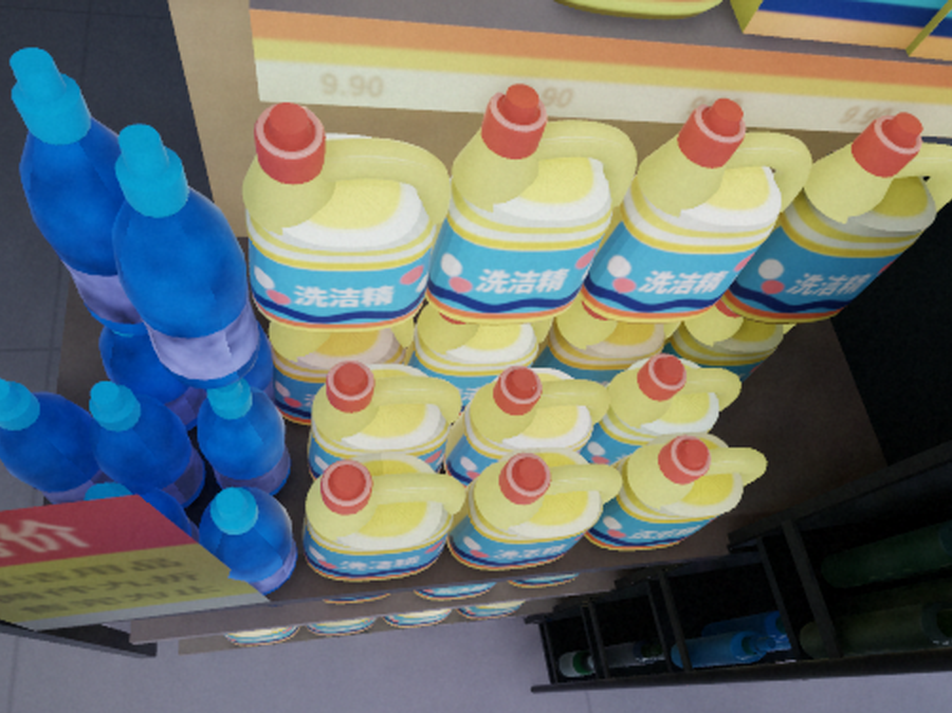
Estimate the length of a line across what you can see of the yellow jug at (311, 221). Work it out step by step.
Real size: about 13.4 cm
Edges: (245, 203), (430, 253)
Size in pixels = sqrt((430 - 245)^2 + (253 - 203)^2) = 192 px
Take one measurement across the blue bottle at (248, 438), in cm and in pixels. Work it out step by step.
Real size: about 7.6 cm
Edges: (202, 455), (284, 427)
Size in pixels = sqrt((284 - 202)^2 + (455 - 427)^2) = 87 px
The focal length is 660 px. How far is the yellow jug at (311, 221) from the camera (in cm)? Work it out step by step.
Distance from the camera = focal length * real size / size in pixels = 660 * 13.4 / 192 = 46.1 cm
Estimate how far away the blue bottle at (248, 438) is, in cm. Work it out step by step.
Distance from the camera = focal length * real size / size in pixels = 660 * 7.6 / 87 = 57.7 cm
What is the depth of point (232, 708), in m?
1.435
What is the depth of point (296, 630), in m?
1.286
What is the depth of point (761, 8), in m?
0.421
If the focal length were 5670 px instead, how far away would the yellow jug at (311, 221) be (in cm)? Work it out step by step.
Distance from the camera = focal length * real size / size in pixels = 5670 * 13.4 / 192 = 395.7 cm
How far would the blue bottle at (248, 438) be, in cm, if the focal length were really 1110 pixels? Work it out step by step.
Distance from the camera = focal length * real size / size in pixels = 1110 * 7.6 / 87 = 97.0 cm
